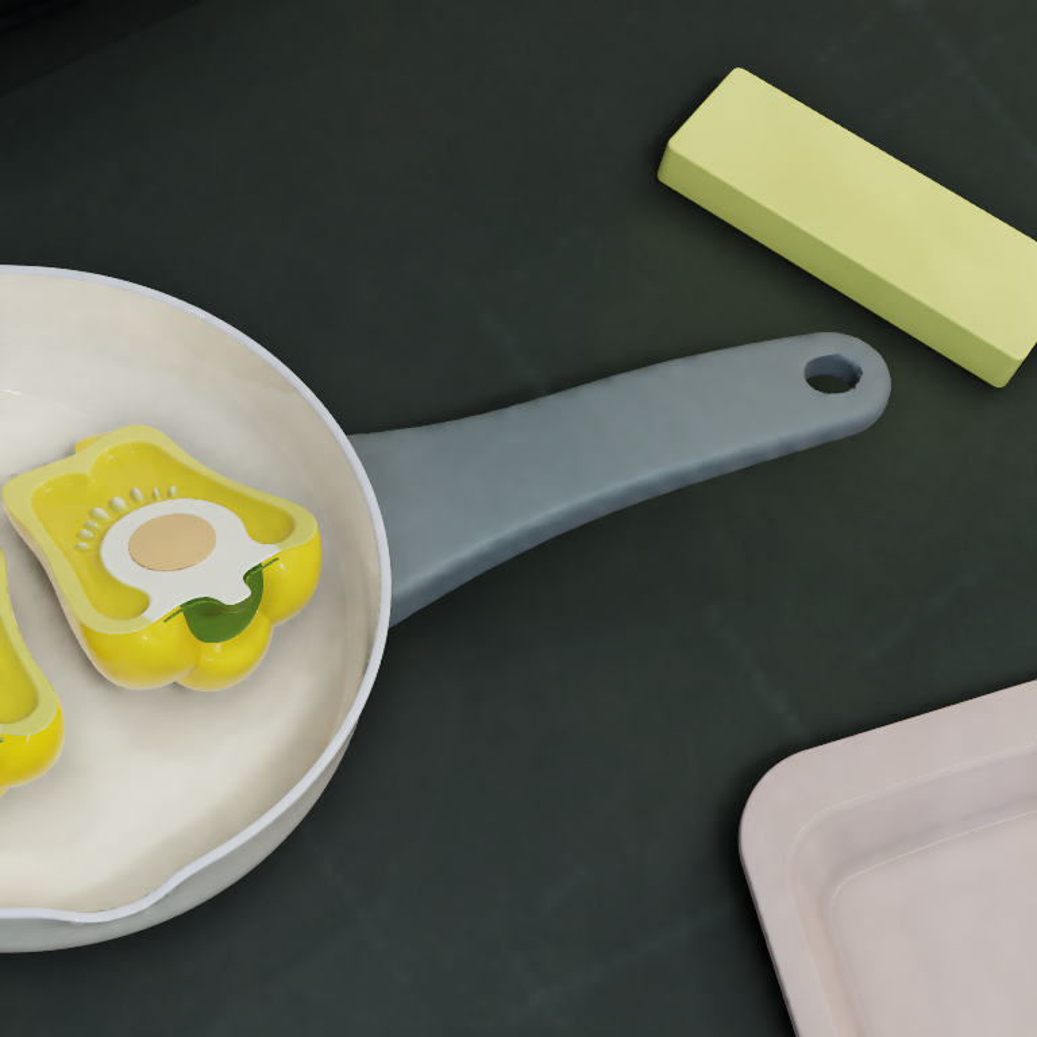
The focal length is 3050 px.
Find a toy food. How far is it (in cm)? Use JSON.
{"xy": [182, 612], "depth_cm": 46.8}
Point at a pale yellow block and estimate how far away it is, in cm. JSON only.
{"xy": [787, 191], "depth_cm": 55.5}
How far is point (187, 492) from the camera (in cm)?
49.1
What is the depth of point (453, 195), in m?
0.56
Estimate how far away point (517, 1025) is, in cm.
46.9
